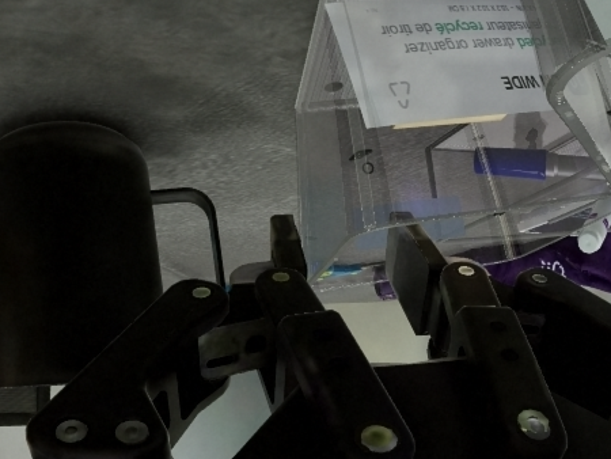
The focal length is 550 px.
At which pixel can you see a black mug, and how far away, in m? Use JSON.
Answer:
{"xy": [49, 179], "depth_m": 0.186}

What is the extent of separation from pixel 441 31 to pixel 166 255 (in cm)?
36.5

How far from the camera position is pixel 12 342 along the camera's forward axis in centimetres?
16.9

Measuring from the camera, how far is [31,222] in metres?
0.180

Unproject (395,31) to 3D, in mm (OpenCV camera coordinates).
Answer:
(27, -56, 150)

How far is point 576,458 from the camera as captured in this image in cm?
7.9

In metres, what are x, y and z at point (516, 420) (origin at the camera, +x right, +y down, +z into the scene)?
(0.034, 0.029, 0.079)

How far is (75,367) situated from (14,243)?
5.1cm

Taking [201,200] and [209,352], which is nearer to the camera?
[209,352]

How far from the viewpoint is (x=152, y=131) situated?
23.4cm

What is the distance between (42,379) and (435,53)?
16.1 centimetres

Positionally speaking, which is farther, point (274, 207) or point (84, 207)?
point (274, 207)

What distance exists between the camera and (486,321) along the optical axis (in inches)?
4.10

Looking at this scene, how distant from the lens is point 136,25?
0.158 m

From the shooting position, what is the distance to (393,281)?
17.1cm

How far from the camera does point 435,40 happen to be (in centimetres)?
15.0

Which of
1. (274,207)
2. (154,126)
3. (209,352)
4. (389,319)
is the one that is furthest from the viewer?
(389,319)

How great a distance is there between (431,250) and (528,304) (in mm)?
32
